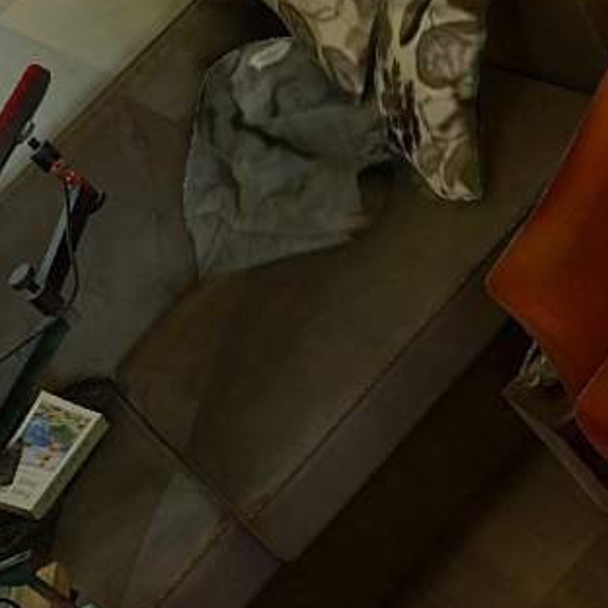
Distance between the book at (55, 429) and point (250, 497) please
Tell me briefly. Roughly 0.44 metres in a straight line.
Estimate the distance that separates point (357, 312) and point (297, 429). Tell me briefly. Best guess: 0.20 metres.
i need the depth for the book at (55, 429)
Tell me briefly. About 2.21 metres.
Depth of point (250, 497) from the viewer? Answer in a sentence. I'd say 1.92 metres.
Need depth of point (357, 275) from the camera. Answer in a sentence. I'd say 2.08 metres.
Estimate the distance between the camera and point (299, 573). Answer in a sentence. It's about 2.00 metres away.
